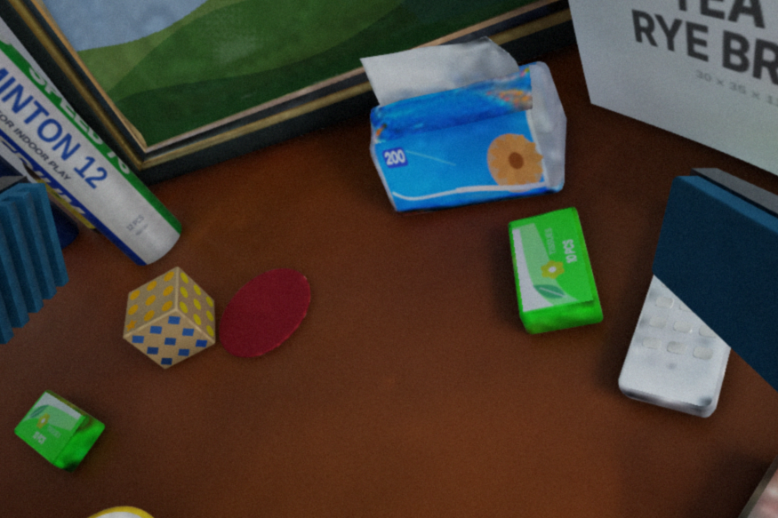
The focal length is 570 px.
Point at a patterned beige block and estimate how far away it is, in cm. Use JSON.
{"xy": [183, 322], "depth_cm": 47.1}
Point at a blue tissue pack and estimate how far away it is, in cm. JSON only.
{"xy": [516, 126], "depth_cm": 40.0}
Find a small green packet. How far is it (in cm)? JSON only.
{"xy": [57, 430], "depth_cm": 48.8}
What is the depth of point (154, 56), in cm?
62.9
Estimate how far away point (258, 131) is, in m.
0.654
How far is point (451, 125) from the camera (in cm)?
42.2
